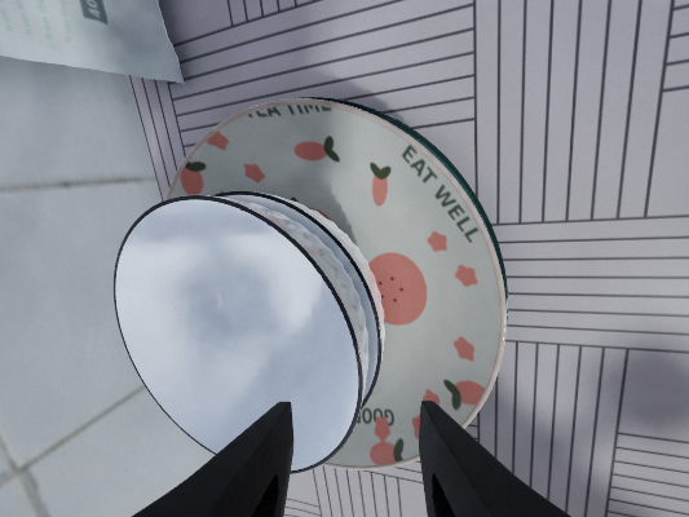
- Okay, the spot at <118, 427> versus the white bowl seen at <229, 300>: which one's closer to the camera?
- the white bowl seen at <229, 300>
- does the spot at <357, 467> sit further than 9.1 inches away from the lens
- no
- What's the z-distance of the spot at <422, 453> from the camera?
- around 3.0 inches
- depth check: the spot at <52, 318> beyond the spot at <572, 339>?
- yes
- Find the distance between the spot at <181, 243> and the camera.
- around 6.0 inches
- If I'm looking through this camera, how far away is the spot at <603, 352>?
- around 6.7 inches
